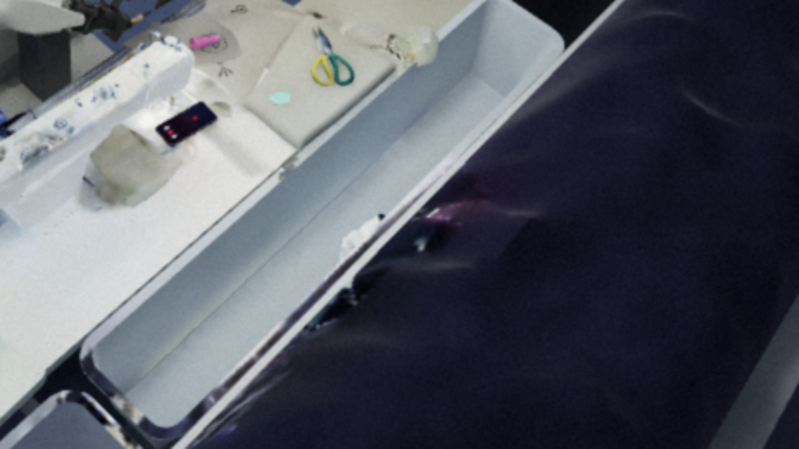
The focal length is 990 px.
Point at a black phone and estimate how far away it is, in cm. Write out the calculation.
Position in the image: (190, 118)
Endpoints: (161, 138), (210, 110)
Span in the image = √((210 − 161)² + (138 − 110)²) = 56 px
Real span ≈ 15.6 cm
Distance from the camera = focal length × real span / span in the image = 990 × 15.6 / 56 = 275.8 cm
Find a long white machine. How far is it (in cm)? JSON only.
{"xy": [42, 183], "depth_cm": 226.7}
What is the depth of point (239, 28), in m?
2.833
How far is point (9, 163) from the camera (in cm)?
218.8
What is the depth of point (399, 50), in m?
2.844
